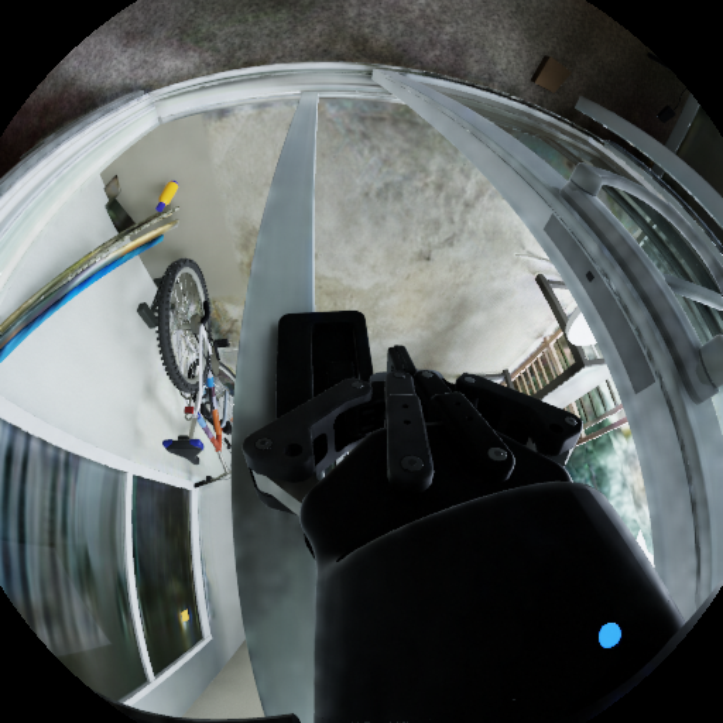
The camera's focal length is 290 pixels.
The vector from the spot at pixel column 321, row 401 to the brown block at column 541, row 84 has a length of 126.9 centimetres.
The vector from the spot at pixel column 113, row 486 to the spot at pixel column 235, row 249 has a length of 127.0 centimetres.
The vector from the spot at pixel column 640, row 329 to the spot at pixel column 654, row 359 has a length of 1.8 centimetres.
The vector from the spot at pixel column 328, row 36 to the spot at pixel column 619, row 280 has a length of 102.1 centimetres.
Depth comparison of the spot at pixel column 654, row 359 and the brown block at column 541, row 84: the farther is the brown block at column 541, row 84.
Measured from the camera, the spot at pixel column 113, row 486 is 87.8 centimetres away.
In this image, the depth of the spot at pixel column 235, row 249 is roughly 129.2 centimetres.
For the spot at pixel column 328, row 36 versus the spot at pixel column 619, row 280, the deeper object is the spot at pixel column 328, row 36.
